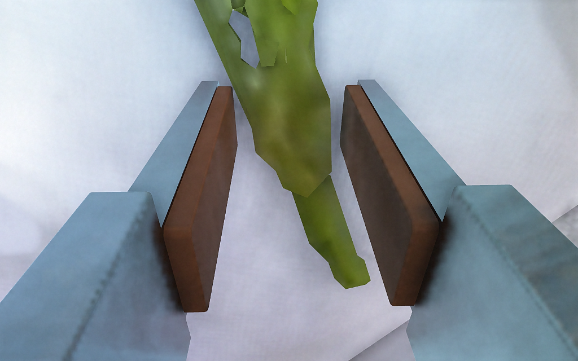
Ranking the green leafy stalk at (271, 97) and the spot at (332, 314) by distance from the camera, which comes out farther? The spot at (332, 314) lies farther out.
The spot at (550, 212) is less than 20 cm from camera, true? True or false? True
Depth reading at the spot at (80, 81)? It's roughly 8.2 cm from the lens.
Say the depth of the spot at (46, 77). Looks like 8.1 cm.
